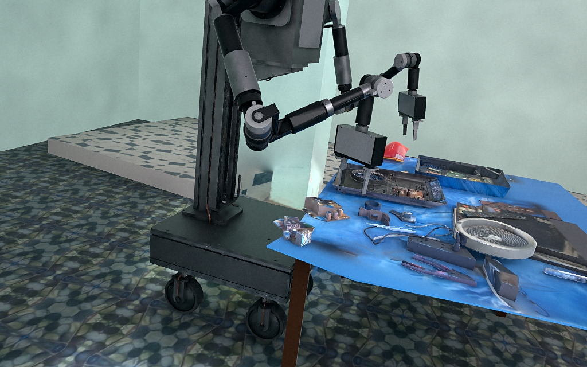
measured distance the round heating coil near [469, 230] to the dark power strip near [424, 245] (m) ... 0.16
sensor-to-dark power strip near [424, 245] distance (m) ... 1.16
the spot at pixel [213, 114] depth (from camera) (m) ... 1.73
the round heating coil near [469, 230] vs the dark open casing near [500, 177] farther ... dark open casing
measured depth of the spot at pixel [257, 278] (m) ... 1.58
